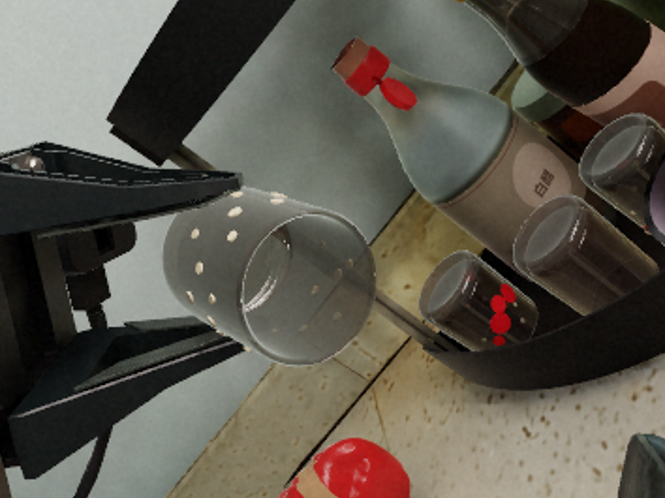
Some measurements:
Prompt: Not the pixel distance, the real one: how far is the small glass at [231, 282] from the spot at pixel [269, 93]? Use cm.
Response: Estimated: 43.4 centimeters.

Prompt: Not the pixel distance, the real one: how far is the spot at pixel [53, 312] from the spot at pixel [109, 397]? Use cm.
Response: Estimated: 5.4 centimeters.

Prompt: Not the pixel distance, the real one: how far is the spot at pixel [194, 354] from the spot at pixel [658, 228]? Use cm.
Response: Estimated: 14.0 centimeters.

